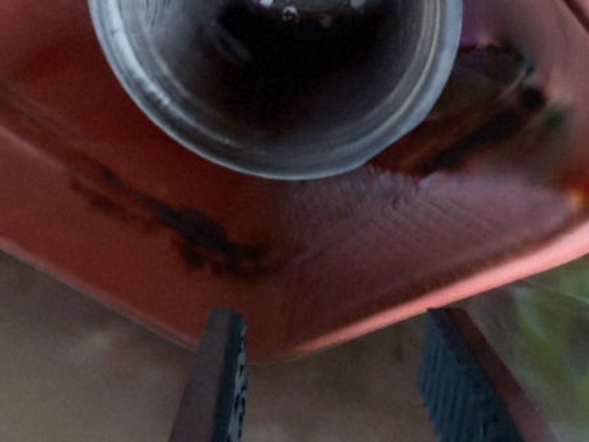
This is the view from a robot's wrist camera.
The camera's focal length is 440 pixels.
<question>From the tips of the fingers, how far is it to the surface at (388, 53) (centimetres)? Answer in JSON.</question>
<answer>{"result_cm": 17.2}</answer>
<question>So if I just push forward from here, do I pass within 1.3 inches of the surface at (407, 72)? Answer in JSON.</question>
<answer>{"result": false}</answer>
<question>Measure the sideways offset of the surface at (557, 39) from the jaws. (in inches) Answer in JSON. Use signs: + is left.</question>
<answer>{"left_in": -2.7}</answer>
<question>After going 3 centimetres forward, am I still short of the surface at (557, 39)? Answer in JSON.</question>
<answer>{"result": true}</answer>
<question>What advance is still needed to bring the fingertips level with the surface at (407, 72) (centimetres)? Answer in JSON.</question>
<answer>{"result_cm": 11.7}</answer>
